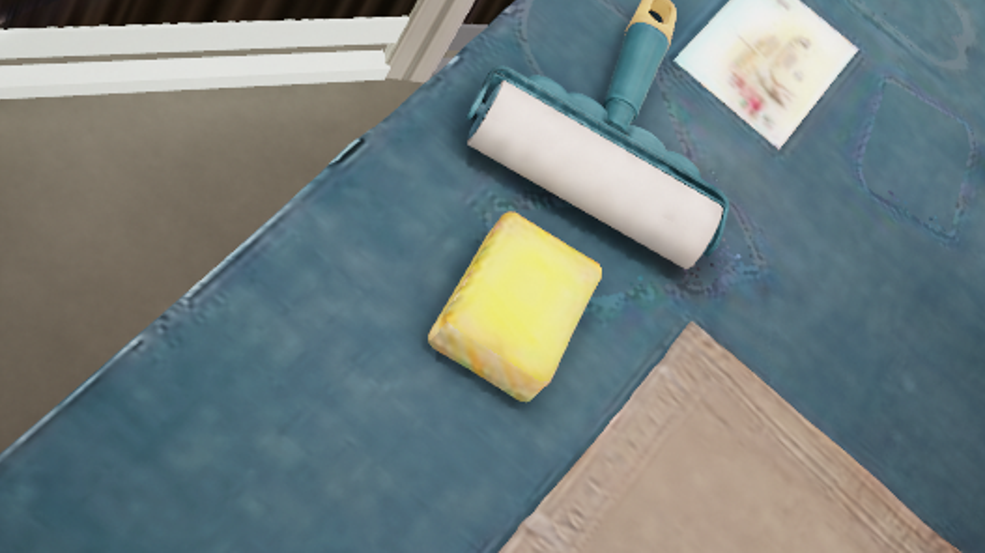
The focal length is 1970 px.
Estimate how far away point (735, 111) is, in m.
1.348
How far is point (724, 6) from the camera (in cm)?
141.2
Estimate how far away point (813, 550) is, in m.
1.143
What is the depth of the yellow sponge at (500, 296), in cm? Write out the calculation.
Real span ≈ 7.1 cm
Opposite edges: (463, 274), (569, 337)
Span in pixels = sqrt((569 - 463)^2 + (337 - 274)^2) = 123 px
Distance from the camera = focal length * real span / span in pixels = 1970 * 7.1 / 123 = 113.7 cm
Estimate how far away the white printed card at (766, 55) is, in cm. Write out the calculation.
Real span ≈ 9.4 cm
Opposite edges: (718, 14), (818, 99)
Span in pixels = sqrt((818 - 718)^2 + (99 - 14)^2) = 131 px
Distance from the camera = focal length * real span / span in pixels = 1970 * 9.4 / 131 = 141.4 cm
